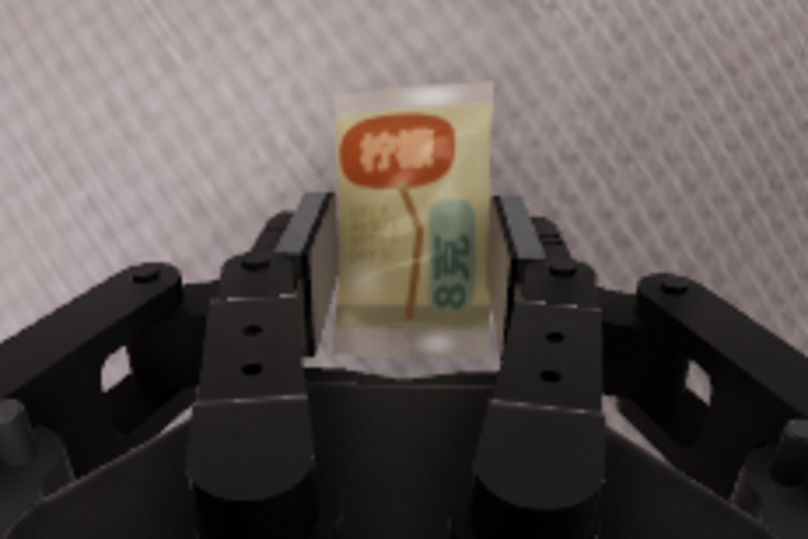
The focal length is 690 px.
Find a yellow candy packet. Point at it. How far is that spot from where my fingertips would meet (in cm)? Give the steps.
Where the fingertips would meet: pixel (412, 243), depth ~ 15.4 cm
Yellow candy packet: pixel (414, 173), depth ~ 15.8 cm
Ahead = object depth - fingertip depth = 15.8 - 15.4 = 0.4 cm
Right of the fingertips ~ 0.1 cm
Down from the fingertips ~ -1.6 cm
Straight-line distance = sqrt(ahead**2 + right**2 + down**2) = sqrt(0.4**2 + 0.1**2 + (-1.6)**2) = 1.7 cm
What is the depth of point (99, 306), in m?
0.099
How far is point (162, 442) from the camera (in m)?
0.072
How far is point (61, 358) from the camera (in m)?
0.085
